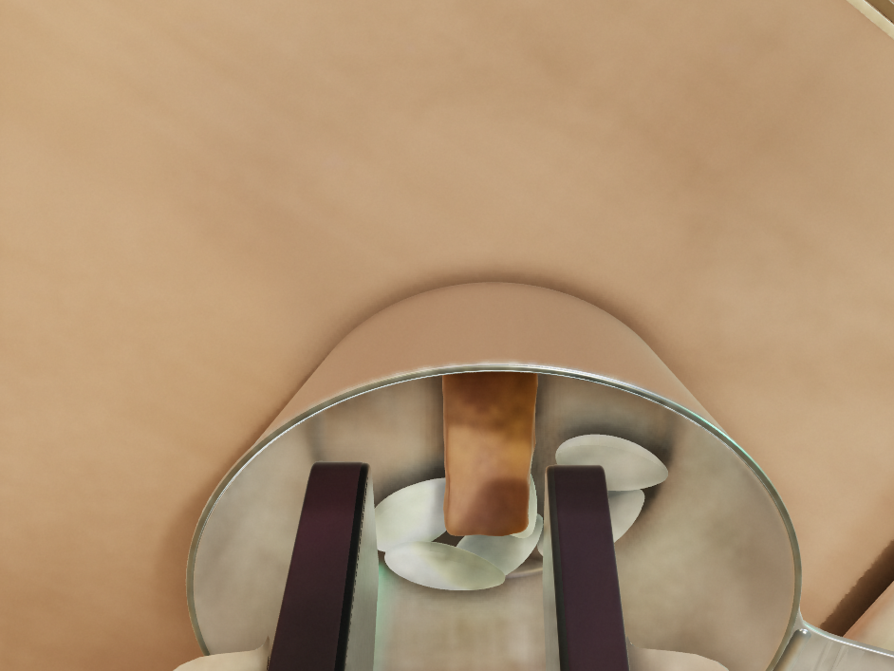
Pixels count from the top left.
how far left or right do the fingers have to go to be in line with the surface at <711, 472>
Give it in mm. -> 33 mm right
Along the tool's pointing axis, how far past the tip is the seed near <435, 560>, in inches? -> 0.5 in
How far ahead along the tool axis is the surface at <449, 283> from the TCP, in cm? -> 2.3 cm
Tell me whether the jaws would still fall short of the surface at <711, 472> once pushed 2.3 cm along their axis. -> no
